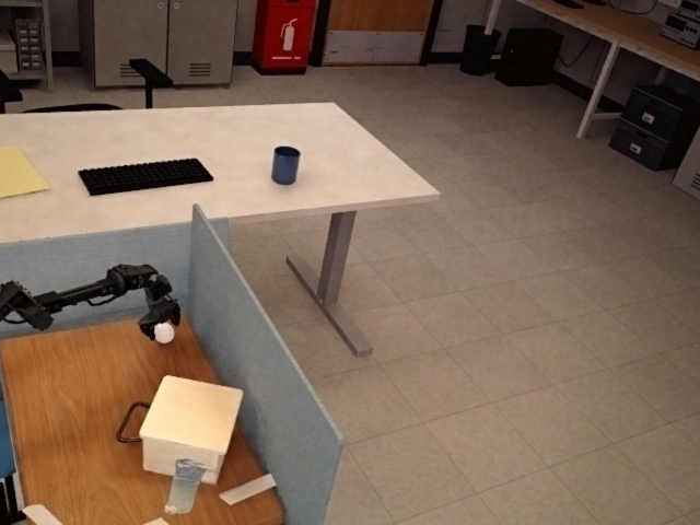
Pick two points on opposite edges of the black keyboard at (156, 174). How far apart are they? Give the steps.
Real size ≈ 35.5 cm
Edges: (83, 183), (206, 169)
Size in the image = √((206 − 83)² + (183 − 169)²) = 124 px
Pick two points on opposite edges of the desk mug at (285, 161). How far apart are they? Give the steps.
Real size ≈ 12.1 cm
Edges: (283, 184), (287, 146)
Size in the image = √((287 − 283)² + (184 − 146)²) = 38 px
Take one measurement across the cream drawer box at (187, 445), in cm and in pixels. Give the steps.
Real size ≈ 16.0 cm
Edges: (139, 432), (224, 456)
Size in the image = √((224 − 139)² + (456 − 432)²) = 88 px
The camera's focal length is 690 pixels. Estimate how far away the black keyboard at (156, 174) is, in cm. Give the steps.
Distance from the camera = focal length × real size ÷ size in the image = 690 × 35.5 ÷ 124 = 197.5 cm
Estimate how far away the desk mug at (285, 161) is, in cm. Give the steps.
Distance from the camera = focal length × real size ÷ size in the image = 690 × 12.1 ÷ 38 = 219.7 cm
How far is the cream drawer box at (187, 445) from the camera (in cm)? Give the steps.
Distance from the camera = focal length × real size ÷ size in the image = 690 × 16.0 ÷ 88 = 125.5 cm
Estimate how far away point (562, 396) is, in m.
2.572
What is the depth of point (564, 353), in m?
2.791
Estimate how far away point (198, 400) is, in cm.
124.2
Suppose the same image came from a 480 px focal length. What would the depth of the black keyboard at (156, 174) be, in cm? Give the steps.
Distance from the camera = focal length × real size ÷ size in the image = 480 × 35.5 ÷ 124 = 137.4 cm
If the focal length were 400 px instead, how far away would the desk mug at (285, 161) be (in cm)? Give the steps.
Distance from the camera = focal length × real size ÷ size in the image = 400 × 12.1 ÷ 38 = 127.4 cm
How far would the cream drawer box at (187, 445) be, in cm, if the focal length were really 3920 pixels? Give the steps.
Distance from the camera = focal length × real size ÷ size in the image = 3920 × 16.0 ÷ 88 = 712.7 cm
